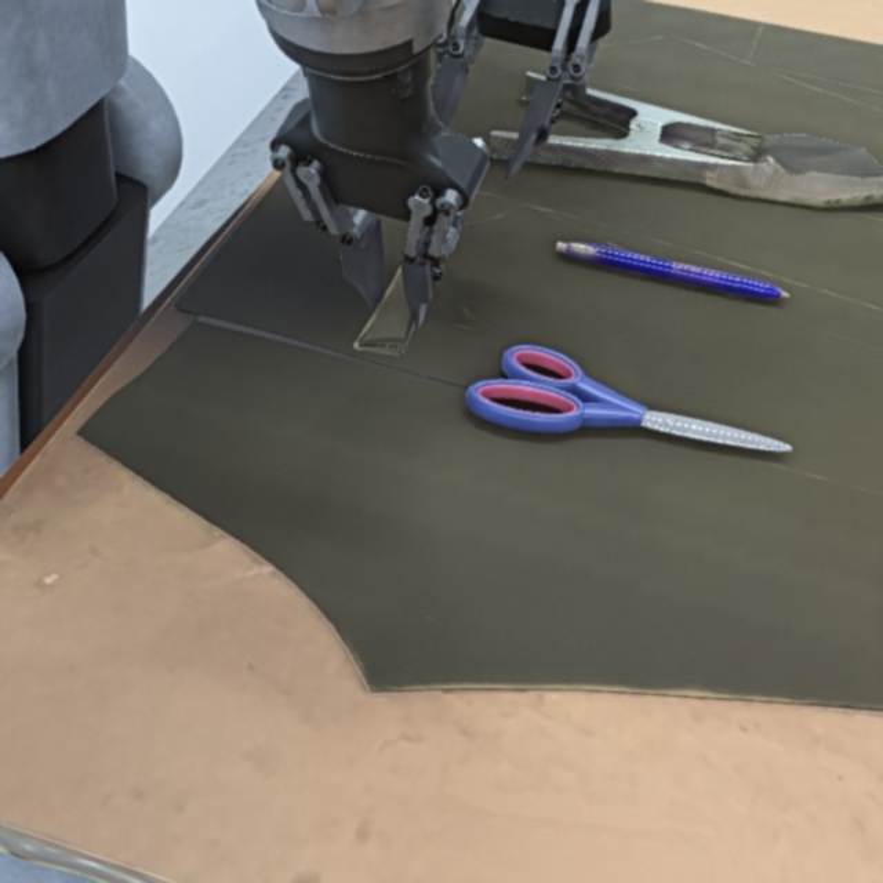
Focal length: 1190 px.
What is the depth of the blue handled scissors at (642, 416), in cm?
66.4
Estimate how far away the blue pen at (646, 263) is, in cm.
77.0
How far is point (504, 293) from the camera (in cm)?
76.0
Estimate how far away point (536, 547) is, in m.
0.607
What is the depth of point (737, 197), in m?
0.858
